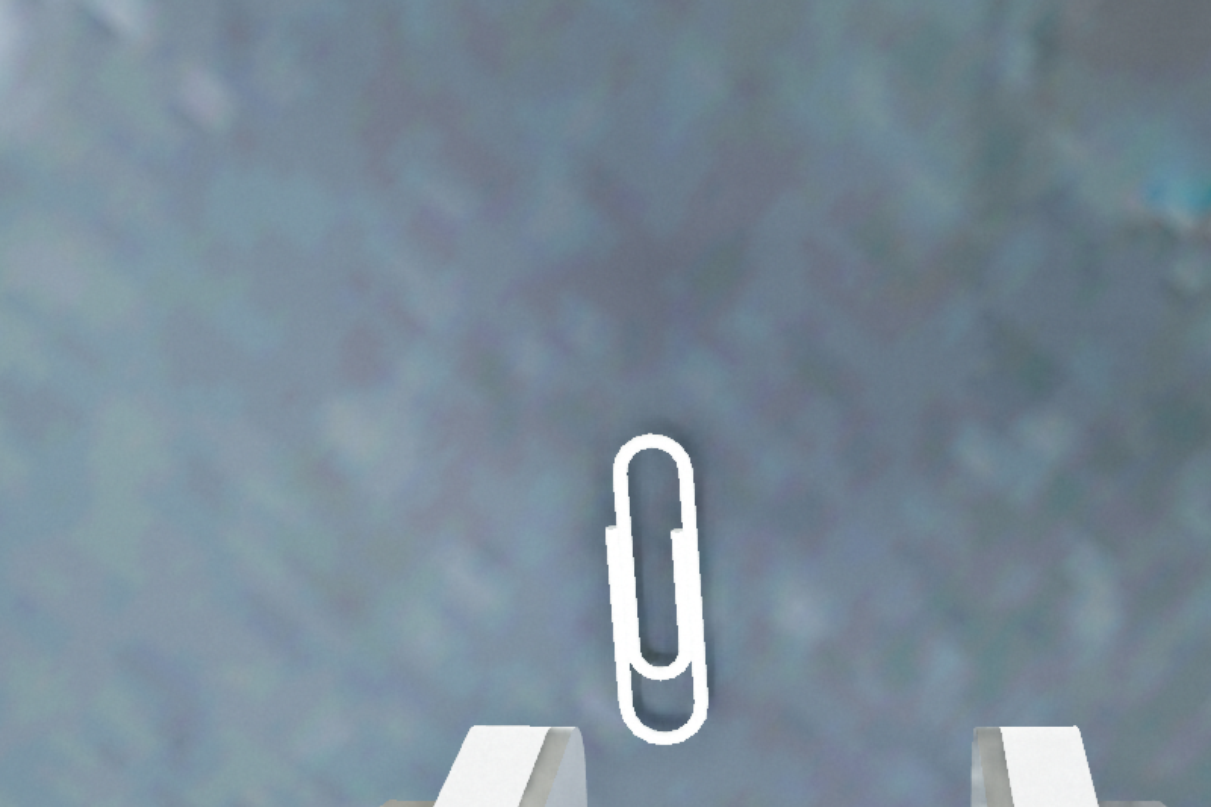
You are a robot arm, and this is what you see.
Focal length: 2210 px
A ruler laid along the paperclip at pixel (684, 559) would read about 28 mm.
The paperclip at pixel (684, 559) has a depth from the camera of 189 mm.
